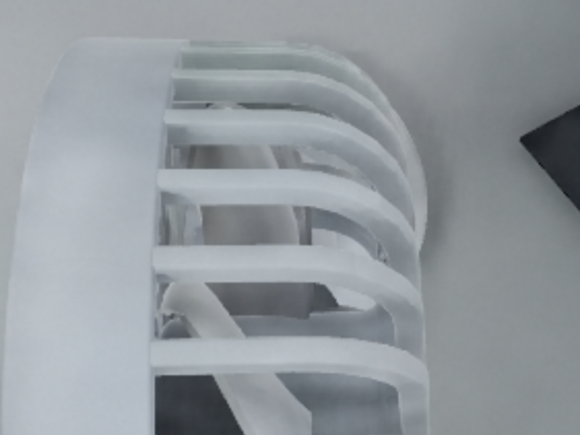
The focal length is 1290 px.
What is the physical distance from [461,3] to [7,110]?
4.40 inches

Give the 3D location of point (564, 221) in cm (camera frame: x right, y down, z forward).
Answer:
(6.8, 0.1, 31.7)

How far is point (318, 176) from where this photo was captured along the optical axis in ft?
0.397

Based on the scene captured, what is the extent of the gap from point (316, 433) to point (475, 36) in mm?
184

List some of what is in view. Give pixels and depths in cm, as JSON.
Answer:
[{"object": "white desk fan", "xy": [279, 271], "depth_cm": 11.5}]

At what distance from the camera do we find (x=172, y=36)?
0.310 meters

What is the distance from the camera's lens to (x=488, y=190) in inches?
12.42

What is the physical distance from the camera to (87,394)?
0.109 metres

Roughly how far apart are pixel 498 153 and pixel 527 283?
3.4cm

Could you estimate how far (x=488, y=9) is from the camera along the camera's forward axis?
0.306 metres

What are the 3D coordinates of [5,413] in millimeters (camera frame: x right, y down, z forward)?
(-24, 17, 108)

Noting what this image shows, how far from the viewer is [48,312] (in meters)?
0.112

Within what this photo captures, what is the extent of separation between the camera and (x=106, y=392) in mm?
109

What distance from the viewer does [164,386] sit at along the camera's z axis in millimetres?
145
